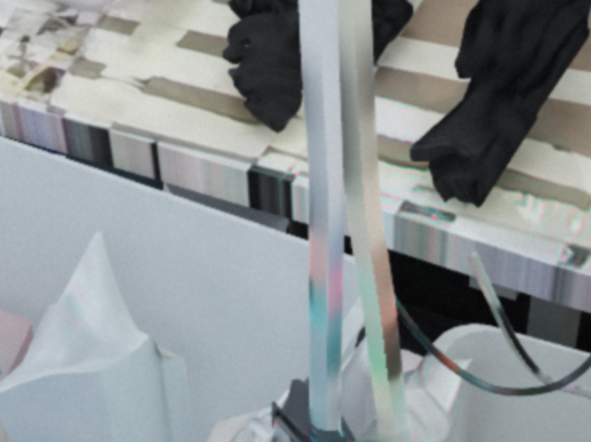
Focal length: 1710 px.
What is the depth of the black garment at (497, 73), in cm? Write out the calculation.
Real size ≈ 8.6 cm
Edges: (459, 49), (544, 102)
Size in pixels = √((544 − 459)² + (102 − 49)²) = 100 px
Depth = focal length × real size / size in pixels = 1710 × 8.6 / 100 = 147.1 cm
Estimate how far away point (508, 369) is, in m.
1.506
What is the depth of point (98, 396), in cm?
143.9
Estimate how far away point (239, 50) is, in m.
1.566
